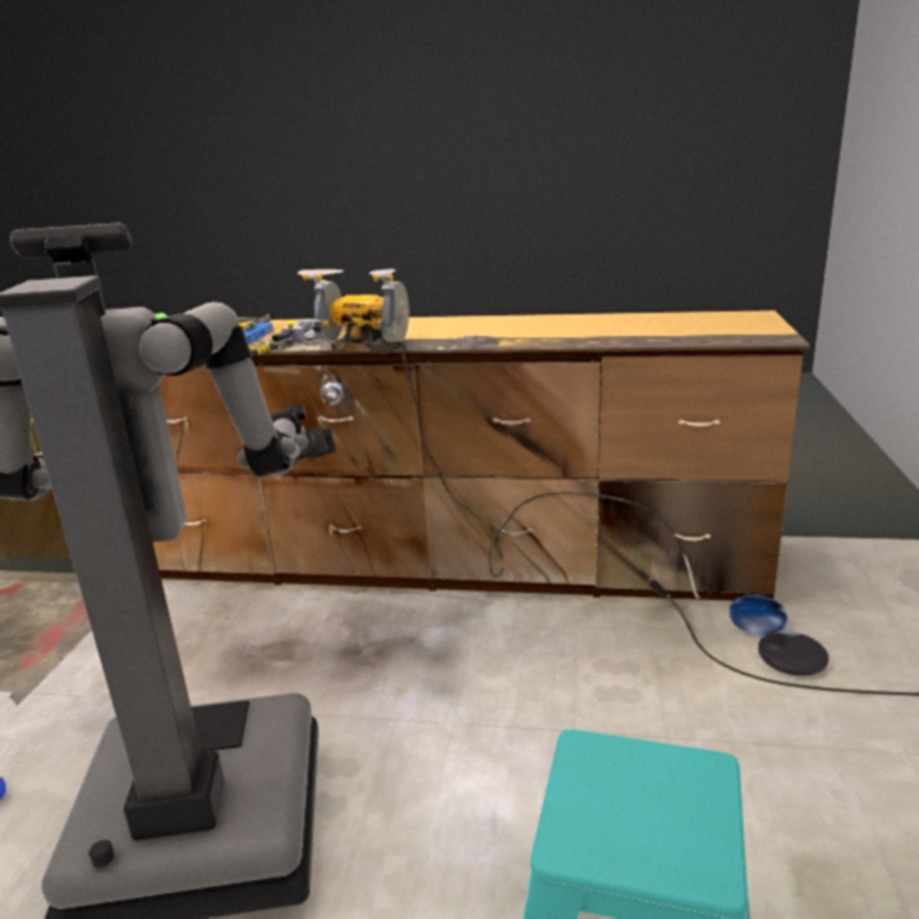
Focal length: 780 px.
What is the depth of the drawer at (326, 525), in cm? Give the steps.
Real size ≈ 53.1 cm
Endpoints: (267, 524), (426, 527)
Size in the image = √((426 − 267)² + (527 − 524)²) = 159 px
Depth = focal length × real size / size in the image = 780 × 53.1 / 159 = 260.5 cm
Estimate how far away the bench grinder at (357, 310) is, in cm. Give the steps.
Real size ≈ 27.1 cm
Endpoints: (314, 310), (409, 310)
Size in the image = 409 − 314 = 95 px
Depth = focal length × real size / size in the image = 780 × 27.1 / 95 = 222.5 cm
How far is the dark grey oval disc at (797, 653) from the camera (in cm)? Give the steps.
Real size ≈ 18.5 cm
Endpoints: (758, 653), (828, 653)
Size in the image = 828 − 758 = 70 px
Depth = focal length × real size / size in the image = 780 × 18.5 / 70 = 206.1 cm
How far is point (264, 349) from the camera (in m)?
2.288
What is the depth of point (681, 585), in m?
2.394
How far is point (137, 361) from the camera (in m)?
1.290
